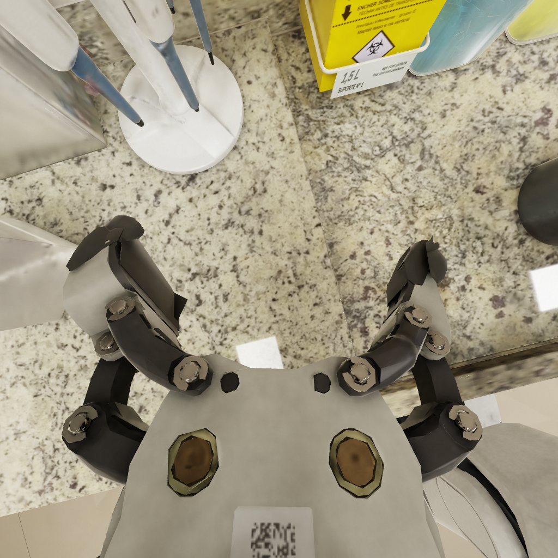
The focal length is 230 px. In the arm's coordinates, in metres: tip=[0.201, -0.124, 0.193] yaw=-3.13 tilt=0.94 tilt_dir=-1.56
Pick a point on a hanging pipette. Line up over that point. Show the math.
Hanging pipette: pixel (60, 47)
Where the gripper would land: (281, 257)
Offset right in the image ≈ -0.137 m
Offset up in the image ≈ 0.119 m
Image right, in the arm's axes = (cos(yaw), sin(yaw)) = (cos(-3.13), sin(-3.13)) = (-1.000, -0.012)
Image up, in the arm's axes = (-sin(yaw), cos(yaw)) = (0.012, -1.000)
Move = offset right × image right + offset up × image up = -0.137 × (-1.000, -0.012) + 0.119 × (0.012, -1.000) = (0.138, -0.117) m
Target = tip + move = (0.201, -0.124) + (0.138, -0.117) = (0.339, -0.241) m
Length of the move = √(0.138² + (-0.117)²) = 0.181 m
Lined up before the move (within 0.02 m)? 0.181 ≥ 0.02, so no
